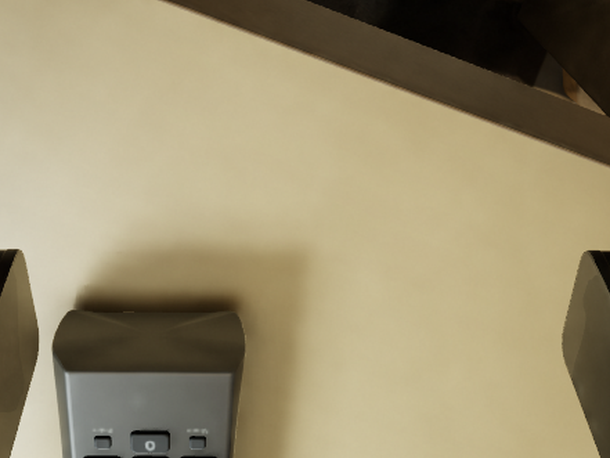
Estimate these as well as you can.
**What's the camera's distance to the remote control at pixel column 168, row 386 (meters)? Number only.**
0.248

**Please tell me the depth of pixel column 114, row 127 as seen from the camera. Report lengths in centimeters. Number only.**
23.6

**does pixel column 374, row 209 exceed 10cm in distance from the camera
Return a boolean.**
true

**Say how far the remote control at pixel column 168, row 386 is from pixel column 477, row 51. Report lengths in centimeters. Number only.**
48.8

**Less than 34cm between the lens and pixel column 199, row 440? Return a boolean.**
true

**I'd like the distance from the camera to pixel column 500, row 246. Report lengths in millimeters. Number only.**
264

